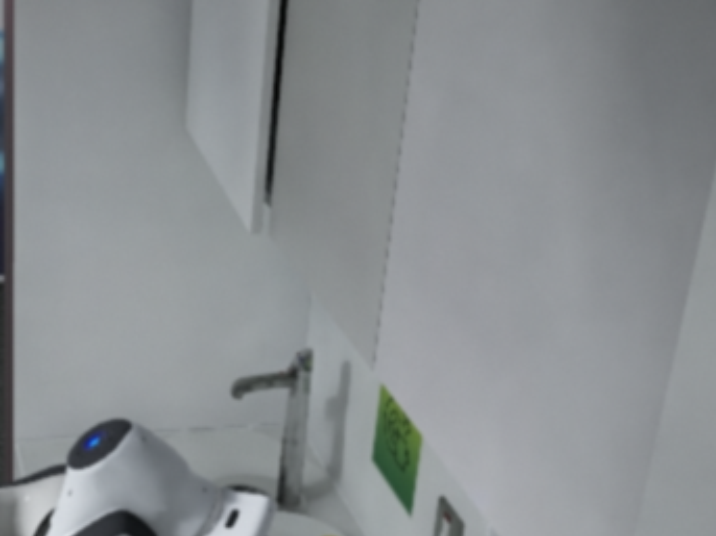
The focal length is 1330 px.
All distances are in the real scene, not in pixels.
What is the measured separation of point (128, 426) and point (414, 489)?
970 mm

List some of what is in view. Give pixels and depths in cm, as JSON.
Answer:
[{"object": "wall cupboard door", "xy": [234, 128], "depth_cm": 199.7}]

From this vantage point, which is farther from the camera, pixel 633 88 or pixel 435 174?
pixel 435 174

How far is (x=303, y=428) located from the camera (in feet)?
7.824

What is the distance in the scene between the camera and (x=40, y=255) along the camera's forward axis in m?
2.448

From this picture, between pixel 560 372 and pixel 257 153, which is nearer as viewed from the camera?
pixel 560 372

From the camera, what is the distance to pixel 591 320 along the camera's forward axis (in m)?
1.050

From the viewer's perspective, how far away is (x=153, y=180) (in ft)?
8.095

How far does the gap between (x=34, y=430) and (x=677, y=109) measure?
189.5 cm

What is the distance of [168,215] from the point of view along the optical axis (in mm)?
2502

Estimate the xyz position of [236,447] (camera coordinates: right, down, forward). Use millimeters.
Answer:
(-242, 359, 2633)

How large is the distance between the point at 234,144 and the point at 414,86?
2.172 feet

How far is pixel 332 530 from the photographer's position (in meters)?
2.342

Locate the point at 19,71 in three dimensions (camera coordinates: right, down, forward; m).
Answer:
(-0.593, -0.344, 2.317)

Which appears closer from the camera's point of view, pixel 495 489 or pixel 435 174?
pixel 495 489

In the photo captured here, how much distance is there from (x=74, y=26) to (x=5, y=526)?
121.9cm

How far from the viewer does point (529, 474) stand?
3.790 ft

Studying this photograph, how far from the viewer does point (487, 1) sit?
121.6cm
